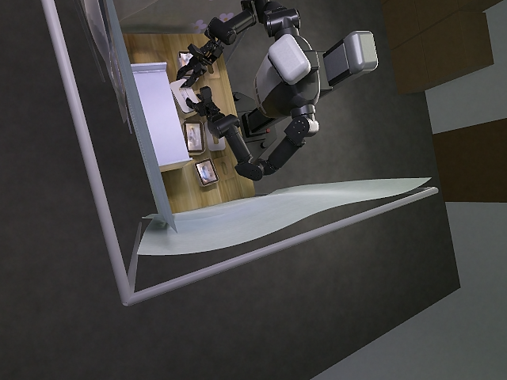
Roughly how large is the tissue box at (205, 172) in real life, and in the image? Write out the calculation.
True size ~ 14.5 cm
Endpoints: (201, 160), (210, 184)
Apparent size = sqrt((210 - 201)**2 + (184 - 160)**2) = 26 px
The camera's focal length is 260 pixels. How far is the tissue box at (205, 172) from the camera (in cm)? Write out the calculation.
Distance = focal length * true size / apparent size = 260 * 14.5 / 26 = 145.0 cm
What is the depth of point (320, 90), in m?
1.167
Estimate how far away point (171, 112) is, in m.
1.146
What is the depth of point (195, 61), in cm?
133.2
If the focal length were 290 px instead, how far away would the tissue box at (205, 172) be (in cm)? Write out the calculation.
Distance = focal length * true size / apparent size = 290 * 14.5 / 26 = 161.7 cm
